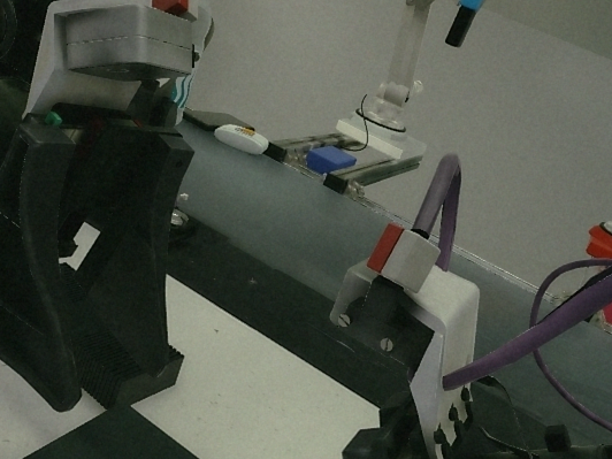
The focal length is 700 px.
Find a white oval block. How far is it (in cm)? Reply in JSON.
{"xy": [229, 132], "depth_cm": 113.9}
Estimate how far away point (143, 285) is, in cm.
36.1
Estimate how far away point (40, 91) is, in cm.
30.0
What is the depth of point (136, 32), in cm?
27.9
